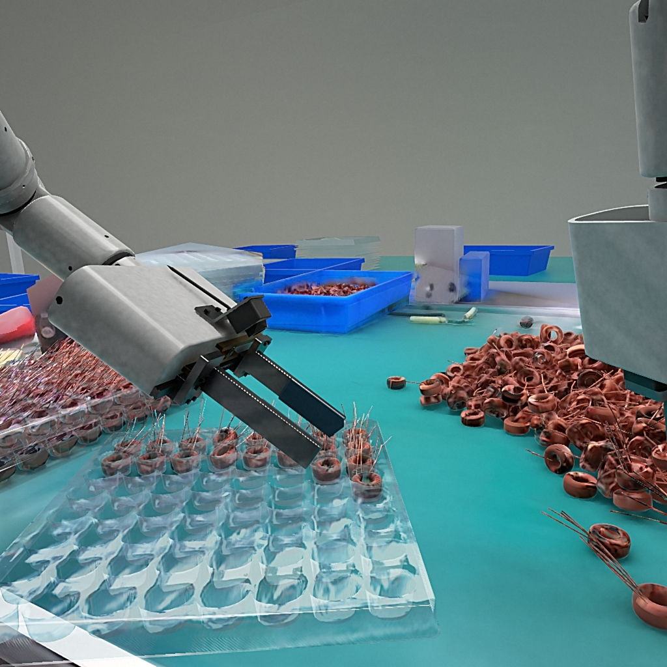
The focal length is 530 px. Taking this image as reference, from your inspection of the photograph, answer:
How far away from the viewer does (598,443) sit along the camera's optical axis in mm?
461

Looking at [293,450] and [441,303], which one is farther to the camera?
[441,303]

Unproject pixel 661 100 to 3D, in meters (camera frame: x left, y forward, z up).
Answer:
(-0.146, 0.236, 0.104)

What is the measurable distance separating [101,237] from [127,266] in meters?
0.04

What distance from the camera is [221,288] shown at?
41.73 inches

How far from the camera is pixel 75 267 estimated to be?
0.40m

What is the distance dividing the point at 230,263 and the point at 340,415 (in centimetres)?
77.0

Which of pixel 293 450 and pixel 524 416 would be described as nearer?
pixel 293 450

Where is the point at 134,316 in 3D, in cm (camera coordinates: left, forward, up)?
(12.5, 33.4, 1.1)

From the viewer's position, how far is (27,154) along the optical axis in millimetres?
403

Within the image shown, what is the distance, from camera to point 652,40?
0.760 ft

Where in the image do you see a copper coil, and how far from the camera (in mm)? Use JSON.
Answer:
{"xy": [519, 363], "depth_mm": 642}

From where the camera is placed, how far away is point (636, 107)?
253 millimetres

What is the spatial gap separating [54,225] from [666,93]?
1.298 feet

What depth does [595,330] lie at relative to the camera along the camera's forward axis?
324 millimetres

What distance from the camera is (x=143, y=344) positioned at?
1.076 ft

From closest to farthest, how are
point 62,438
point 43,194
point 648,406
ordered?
point 43,194
point 648,406
point 62,438
